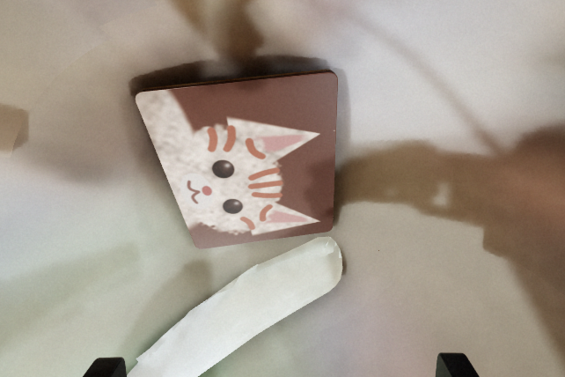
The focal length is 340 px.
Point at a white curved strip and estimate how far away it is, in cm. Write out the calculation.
Pixel: (197, 347)
Opposite edges: (212, 296), (244, 343)
Size in pixels = √((244 - 212)² + (343 - 296)²) = 57 px
Actual size ≈ 3.3 cm
Depth = focal length · actual size / size in pixels = 340 · 3.3 / 57 = 19.7 cm
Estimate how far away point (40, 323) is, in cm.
15.4
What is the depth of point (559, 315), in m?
0.138
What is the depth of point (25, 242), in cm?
14.4
